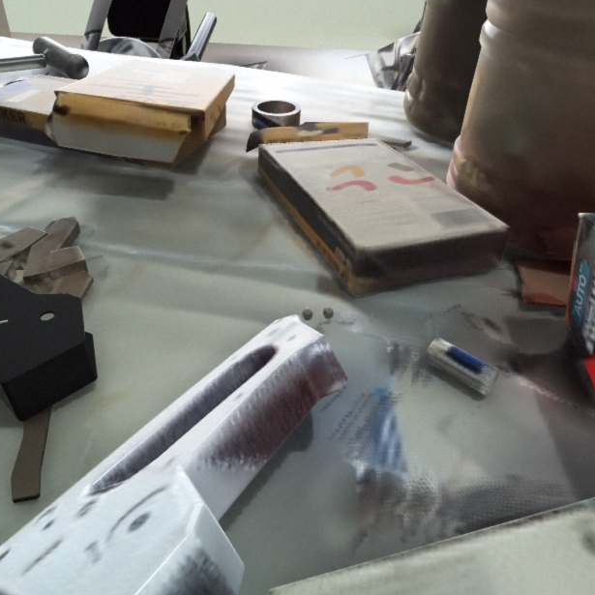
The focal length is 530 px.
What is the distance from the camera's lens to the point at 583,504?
165mm

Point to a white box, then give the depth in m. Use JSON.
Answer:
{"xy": [400, 207], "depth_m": 0.341}

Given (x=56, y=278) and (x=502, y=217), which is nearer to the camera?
(x=56, y=278)

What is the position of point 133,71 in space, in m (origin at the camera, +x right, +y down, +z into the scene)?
(-0.147, -0.203, 0.476)

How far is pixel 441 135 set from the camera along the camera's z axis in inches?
20.04

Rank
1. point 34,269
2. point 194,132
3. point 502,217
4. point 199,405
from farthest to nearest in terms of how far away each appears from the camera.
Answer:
point 194,132 → point 502,217 → point 34,269 → point 199,405

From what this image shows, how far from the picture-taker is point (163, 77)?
1.533 feet

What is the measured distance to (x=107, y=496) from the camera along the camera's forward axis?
16.0cm

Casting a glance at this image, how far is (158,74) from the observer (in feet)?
1.56

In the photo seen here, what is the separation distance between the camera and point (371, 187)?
364 millimetres

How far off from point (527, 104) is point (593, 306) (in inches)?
5.15

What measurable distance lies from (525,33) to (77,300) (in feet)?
0.93

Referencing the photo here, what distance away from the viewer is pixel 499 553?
149 millimetres

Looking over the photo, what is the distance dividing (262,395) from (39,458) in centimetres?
9.8

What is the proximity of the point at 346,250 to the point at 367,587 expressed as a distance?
202mm

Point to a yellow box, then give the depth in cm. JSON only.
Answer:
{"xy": [146, 91], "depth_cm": 41.6}

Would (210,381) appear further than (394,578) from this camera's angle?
Yes

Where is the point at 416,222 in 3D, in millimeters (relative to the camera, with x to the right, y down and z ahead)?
(74, -47, 326)

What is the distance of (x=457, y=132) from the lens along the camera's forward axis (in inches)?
19.53
